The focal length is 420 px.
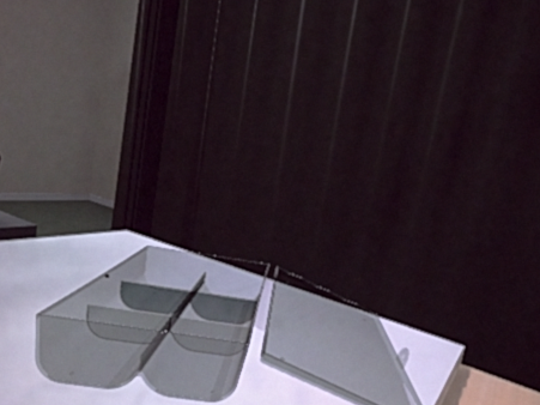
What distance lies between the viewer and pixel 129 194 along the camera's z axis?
1.718 m

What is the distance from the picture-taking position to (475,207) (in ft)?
3.847

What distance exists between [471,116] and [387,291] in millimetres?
606

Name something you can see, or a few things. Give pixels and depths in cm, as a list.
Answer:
- clear divided plastic box [155,308]: 37.7 cm

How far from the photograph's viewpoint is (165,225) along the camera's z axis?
2.087 meters

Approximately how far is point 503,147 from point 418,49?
40.9 cm

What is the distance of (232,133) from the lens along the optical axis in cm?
187.4

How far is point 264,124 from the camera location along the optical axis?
1770mm

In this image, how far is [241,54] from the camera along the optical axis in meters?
1.849

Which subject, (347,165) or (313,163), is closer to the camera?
(347,165)

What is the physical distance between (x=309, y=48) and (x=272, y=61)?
0.716 ft

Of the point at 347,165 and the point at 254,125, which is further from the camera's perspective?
the point at 254,125

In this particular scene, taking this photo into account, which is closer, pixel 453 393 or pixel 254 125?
pixel 453 393

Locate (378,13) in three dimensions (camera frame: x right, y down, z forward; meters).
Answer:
(0.360, -0.616, 1.385)

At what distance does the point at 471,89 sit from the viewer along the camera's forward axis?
3.920 feet

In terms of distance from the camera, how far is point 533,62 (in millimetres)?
1080

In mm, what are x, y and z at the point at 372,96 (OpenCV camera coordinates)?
(349, -355, 1409)

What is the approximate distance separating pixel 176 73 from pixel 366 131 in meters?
1.034
